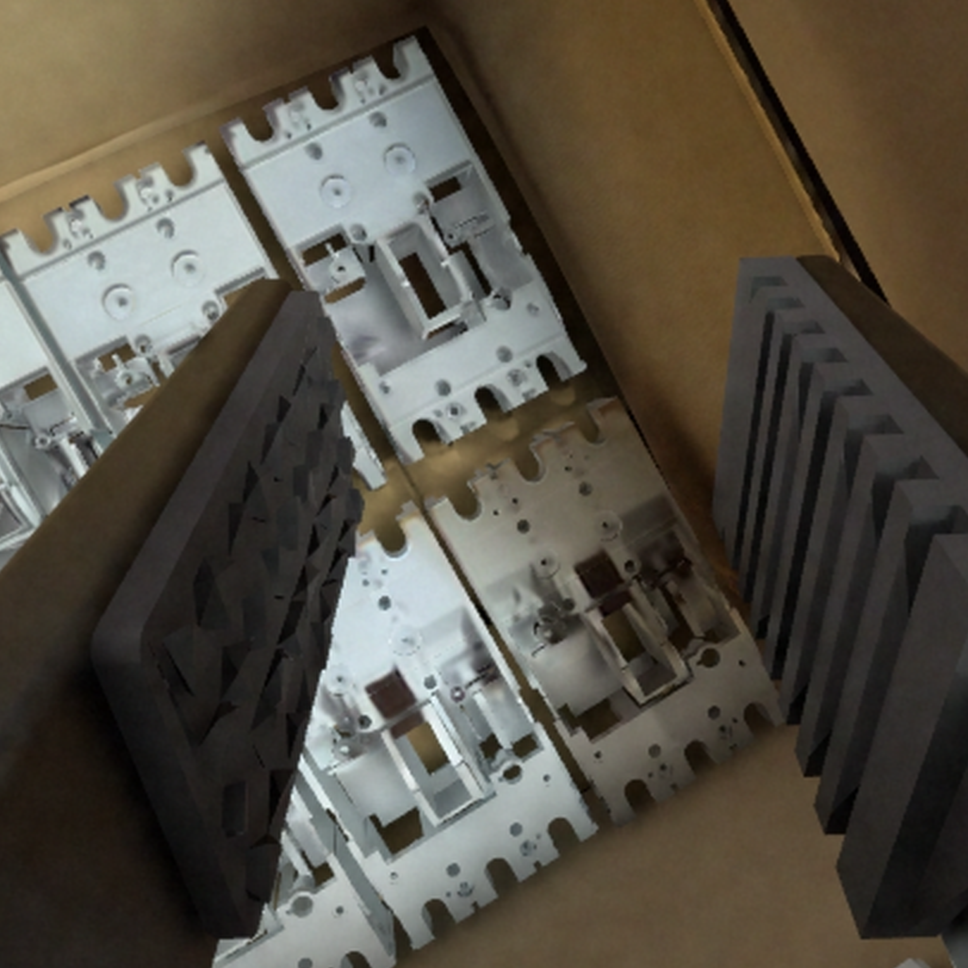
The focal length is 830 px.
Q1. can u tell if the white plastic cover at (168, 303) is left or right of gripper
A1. left

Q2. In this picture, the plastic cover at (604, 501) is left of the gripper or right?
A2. right

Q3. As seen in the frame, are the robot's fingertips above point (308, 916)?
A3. yes

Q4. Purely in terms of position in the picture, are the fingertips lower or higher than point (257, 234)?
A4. lower

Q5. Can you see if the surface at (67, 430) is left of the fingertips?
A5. yes

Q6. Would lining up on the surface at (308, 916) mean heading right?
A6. no

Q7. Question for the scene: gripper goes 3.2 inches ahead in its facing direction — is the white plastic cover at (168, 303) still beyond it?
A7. yes

